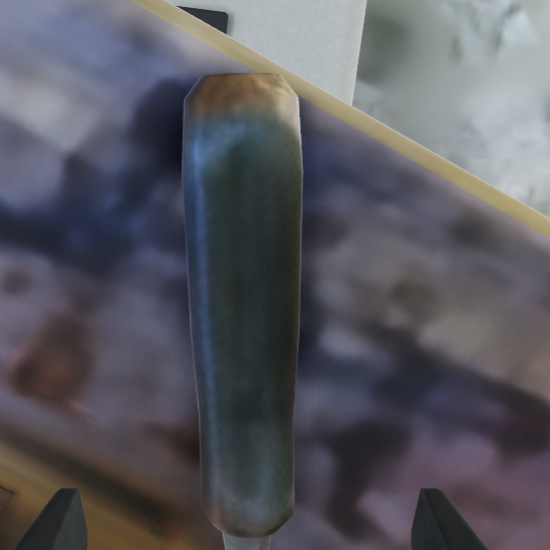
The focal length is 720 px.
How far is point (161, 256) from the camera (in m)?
0.185
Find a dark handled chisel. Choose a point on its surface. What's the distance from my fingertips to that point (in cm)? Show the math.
Where the fingertips would meet: at (249, 509), depth ≈ 12.2 cm
Dark handled chisel: at (246, 371), depth ≈ 16.5 cm
Forward = object depth - fingertip depth = 16.5 - 12.2 = 4.3 cm
Right of the fingertips ≈ -0.1 cm
Down from the fingertips ≈ -1.7 cm
Distance = √(forward² + right² + down²) = √(4.3² + (-0.1)² + (-1.7)²) = 4.6 cm
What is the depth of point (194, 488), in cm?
19.4
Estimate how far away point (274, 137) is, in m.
0.157
